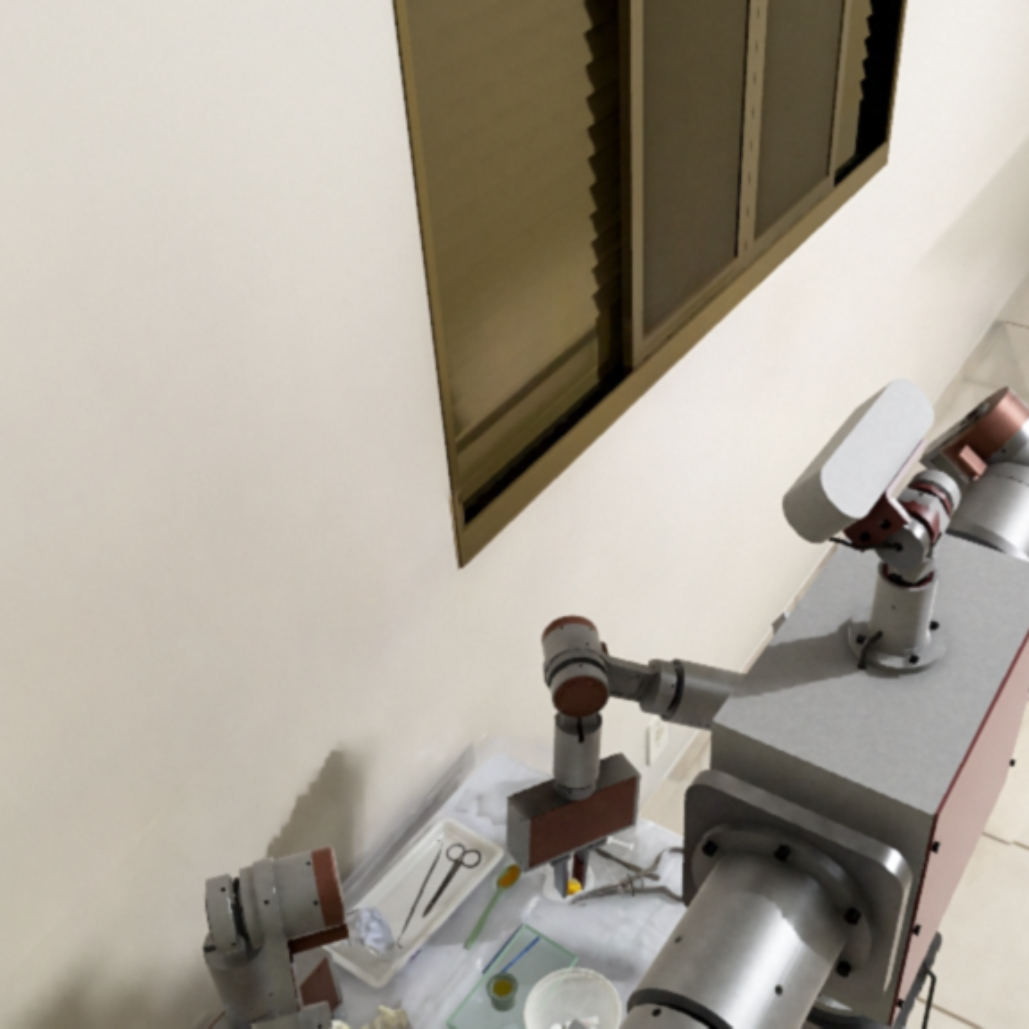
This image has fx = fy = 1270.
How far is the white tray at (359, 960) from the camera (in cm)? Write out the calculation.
Physical size ~ 23.7 cm
Edges: (348, 969), (474, 830)
Size in pixels = sqrt((474 - 348)**2 + (969 - 830)**2) = 188 px
Distance = focal length * physical size / size in pixels = 1270 * 23.7 / 188 = 160.1 cm
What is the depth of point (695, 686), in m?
1.407
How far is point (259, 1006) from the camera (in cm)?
109.4
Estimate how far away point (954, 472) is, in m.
1.314
